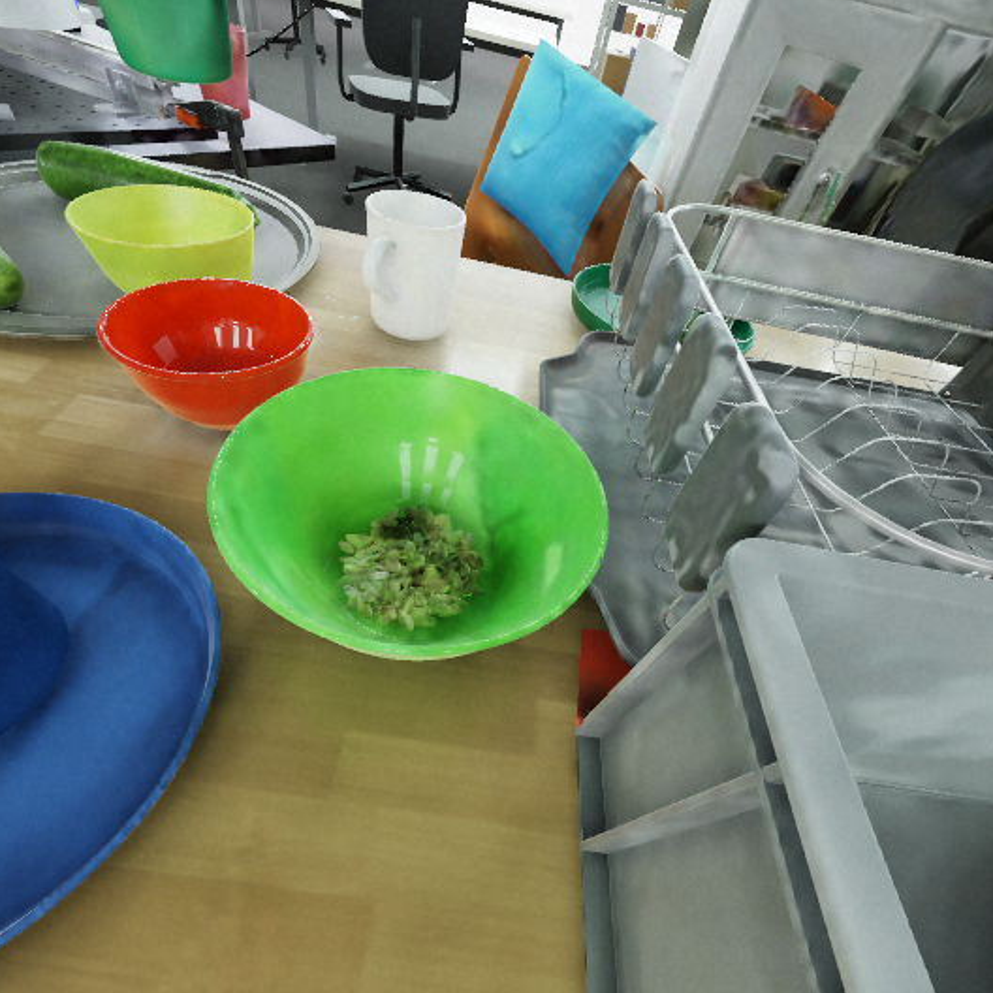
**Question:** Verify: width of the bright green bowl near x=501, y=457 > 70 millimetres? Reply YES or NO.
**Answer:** YES.

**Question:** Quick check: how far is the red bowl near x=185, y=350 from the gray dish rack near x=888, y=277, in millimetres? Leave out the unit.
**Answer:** 500

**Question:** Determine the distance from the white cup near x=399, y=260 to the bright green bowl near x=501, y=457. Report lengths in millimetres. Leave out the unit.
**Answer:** 192

